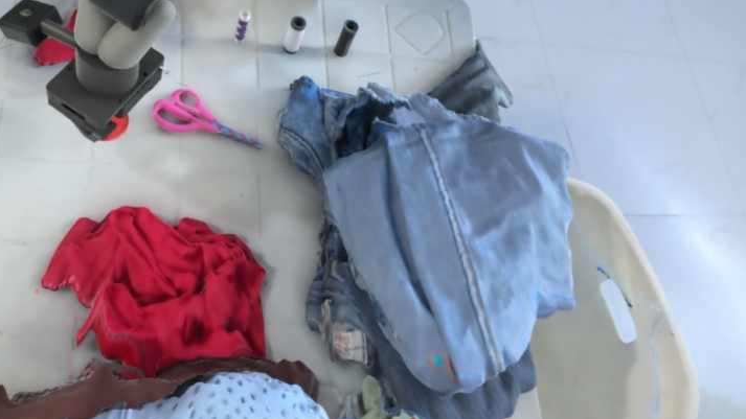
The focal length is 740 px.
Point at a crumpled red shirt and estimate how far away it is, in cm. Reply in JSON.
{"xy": [135, 282], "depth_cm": 74.4}
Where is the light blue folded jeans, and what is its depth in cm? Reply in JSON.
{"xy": [492, 231], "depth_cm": 78.8}
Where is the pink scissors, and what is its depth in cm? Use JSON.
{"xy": [181, 109], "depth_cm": 87.4}
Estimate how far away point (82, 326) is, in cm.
71.8
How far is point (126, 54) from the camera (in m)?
0.67
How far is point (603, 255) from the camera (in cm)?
93.9
